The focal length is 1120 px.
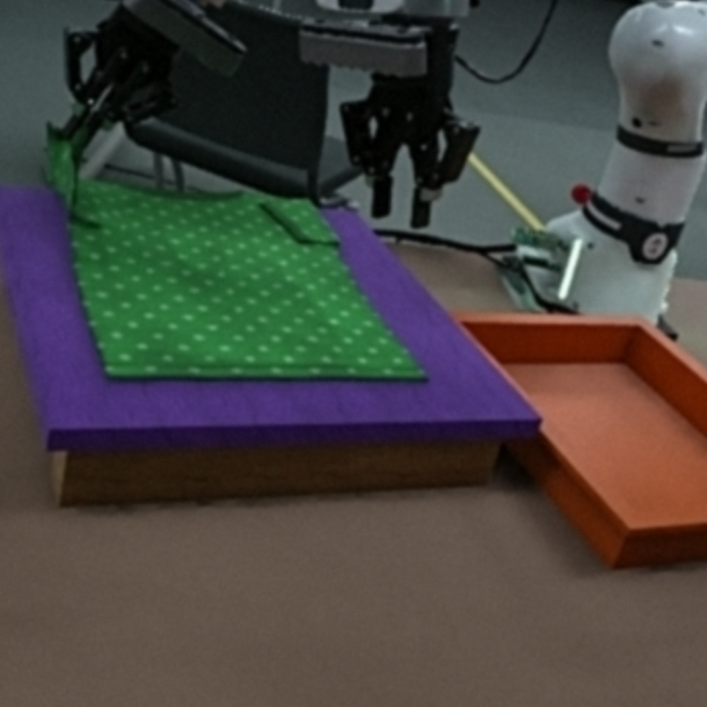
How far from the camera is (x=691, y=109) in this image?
4.106 feet

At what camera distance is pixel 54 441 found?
2.693 feet

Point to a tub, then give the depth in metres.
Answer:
(679,464), 1.164 metres

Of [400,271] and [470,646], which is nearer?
[470,646]

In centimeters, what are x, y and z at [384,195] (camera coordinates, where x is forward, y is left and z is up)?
(103.2, -2.8, 14.7)

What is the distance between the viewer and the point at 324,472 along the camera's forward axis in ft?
3.160

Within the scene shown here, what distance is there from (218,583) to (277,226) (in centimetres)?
50.5

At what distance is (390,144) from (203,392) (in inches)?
11.37

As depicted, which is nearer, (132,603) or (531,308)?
(132,603)

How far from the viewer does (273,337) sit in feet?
3.311

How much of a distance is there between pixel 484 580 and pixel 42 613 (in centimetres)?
35.4

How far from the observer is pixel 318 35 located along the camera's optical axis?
0.918 meters

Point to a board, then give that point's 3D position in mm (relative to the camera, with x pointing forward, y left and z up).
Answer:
[91, 455], at (863, 202, -79)

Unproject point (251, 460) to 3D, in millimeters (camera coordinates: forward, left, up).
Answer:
(925, 85, -88)

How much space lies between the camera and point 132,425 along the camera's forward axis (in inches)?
33.19

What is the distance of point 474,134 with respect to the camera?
961 millimetres

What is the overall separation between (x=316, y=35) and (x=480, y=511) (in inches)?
17.35

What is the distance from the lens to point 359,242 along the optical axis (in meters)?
1.268

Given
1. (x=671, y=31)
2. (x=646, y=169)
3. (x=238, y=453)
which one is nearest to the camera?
(x=238, y=453)
